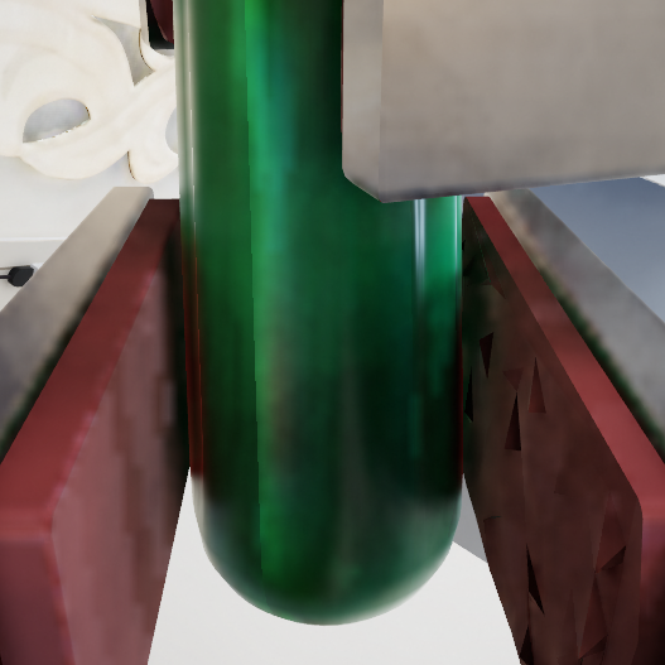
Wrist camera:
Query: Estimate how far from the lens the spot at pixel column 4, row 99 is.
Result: 0.280 m
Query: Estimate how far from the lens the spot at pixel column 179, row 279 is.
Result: 0.066 m
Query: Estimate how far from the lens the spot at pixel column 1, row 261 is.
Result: 1.373 m
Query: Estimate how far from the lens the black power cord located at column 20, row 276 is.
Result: 1.402 m
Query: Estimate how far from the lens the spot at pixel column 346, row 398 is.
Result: 0.056 m
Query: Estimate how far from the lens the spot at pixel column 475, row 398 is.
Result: 0.065 m
